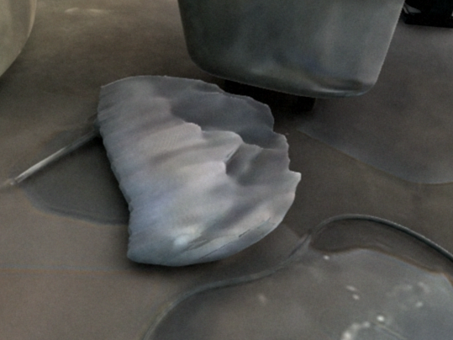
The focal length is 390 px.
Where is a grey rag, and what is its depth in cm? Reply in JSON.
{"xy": [187, 131], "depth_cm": 21.3}
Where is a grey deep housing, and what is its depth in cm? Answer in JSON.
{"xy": [291, 25], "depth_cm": 22.5}
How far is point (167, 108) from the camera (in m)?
0.233
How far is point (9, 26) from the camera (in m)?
0.288
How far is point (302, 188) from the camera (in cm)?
24.3
